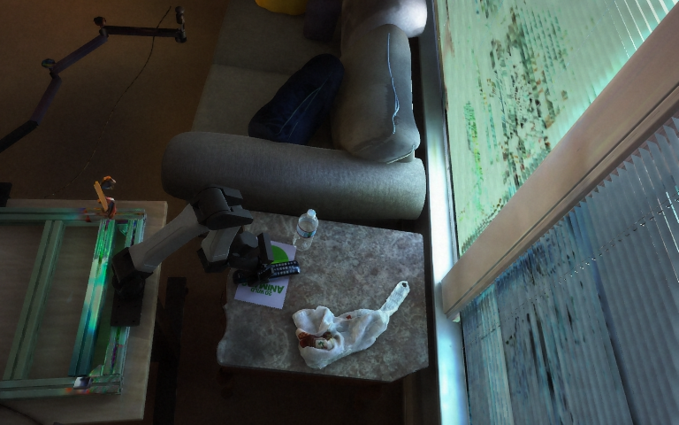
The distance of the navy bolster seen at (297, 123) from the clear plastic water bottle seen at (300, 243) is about 0.46 m.
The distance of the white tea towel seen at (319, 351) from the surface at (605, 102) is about 0.94 m.
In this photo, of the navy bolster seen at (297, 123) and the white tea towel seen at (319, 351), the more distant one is the navy bolster.
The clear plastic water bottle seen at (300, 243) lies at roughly 1.52 m from the camera.
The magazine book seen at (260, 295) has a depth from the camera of 1.46 m.
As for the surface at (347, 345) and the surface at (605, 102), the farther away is the surface at (347, 345).
